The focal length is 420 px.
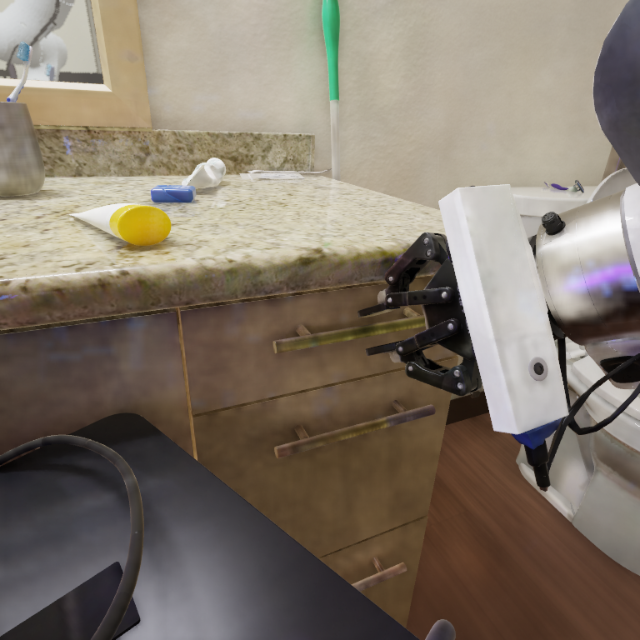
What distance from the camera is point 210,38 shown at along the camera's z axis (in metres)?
0.746

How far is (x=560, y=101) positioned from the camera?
111.2cm

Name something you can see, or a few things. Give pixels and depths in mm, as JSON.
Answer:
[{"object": "cord", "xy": [125, 588], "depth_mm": 155}, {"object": "crumpled white toothpaste tube", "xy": [213, 177], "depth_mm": 650}, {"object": "blue case", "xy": [187, 197], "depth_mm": 538}]

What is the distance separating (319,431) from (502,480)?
98.6 centimetres

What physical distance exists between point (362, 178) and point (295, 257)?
0.682 metres

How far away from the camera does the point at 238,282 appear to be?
34.1cm

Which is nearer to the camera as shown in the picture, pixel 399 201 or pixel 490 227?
pixel 490 227

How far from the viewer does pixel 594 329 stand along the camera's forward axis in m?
0.249

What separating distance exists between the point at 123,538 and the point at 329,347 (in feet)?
0.831

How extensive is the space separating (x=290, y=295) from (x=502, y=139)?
3.135ft

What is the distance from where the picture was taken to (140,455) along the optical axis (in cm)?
29.7

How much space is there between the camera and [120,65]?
693 mm

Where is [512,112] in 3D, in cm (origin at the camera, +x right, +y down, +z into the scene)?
(48.5, -52.1, 106.6)

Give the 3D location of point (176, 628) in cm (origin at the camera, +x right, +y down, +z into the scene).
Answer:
(-6.7, 14.4, 19.8)

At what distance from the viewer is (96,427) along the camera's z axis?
32.2 cm

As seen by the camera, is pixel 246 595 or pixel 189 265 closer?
pixel 246 595

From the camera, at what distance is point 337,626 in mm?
201
